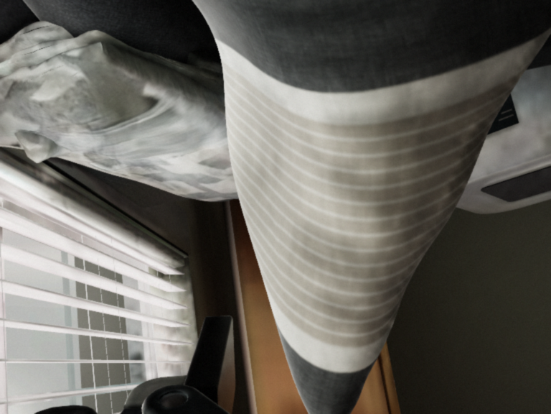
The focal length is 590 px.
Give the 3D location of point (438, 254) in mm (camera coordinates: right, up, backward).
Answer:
(573, -168, -2075)

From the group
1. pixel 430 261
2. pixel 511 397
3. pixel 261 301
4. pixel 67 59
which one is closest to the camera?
pixel 67 59

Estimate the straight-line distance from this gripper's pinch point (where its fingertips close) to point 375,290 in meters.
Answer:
0.03

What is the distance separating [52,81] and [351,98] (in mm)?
336

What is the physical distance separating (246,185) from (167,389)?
14.5 cm

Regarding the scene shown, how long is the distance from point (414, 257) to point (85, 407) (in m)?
0.13

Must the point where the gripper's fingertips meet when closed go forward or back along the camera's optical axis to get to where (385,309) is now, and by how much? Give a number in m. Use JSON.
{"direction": "forward", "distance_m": 0.038}

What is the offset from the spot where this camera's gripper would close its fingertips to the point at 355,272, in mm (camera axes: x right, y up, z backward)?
(-4, 12, -31)

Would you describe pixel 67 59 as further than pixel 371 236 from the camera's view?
Yes

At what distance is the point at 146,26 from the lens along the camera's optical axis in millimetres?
454

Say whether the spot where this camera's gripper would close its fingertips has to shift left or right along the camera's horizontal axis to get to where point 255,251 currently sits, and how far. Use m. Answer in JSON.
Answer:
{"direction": "left", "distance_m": 0.039}

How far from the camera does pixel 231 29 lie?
20.6 cm

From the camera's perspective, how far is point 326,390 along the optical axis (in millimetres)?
216

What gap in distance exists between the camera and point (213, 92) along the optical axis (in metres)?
0.57

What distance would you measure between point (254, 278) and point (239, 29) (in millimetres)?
1289

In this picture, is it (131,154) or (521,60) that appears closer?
(521,60)

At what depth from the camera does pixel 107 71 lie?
445mm

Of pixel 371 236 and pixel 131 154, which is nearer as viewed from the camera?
pixel 371 236

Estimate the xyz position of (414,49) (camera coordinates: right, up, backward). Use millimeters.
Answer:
(42, 47, -178)

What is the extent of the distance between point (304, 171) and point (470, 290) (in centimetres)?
194.1

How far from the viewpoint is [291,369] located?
0.23 meters

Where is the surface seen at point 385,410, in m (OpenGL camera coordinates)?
(0.238, -0.440, -1.275)

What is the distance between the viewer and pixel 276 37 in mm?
185

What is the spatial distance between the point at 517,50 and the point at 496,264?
1932 millimetres

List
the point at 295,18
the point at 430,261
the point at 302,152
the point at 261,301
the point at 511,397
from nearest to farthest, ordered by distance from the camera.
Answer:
the point at 295,18 < the point at 302,152 < the point at 261,301 < the point at 511,397 < the point at 430,261

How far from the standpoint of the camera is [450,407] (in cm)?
196.4

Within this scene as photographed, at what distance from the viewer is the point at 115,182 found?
0.92 metres
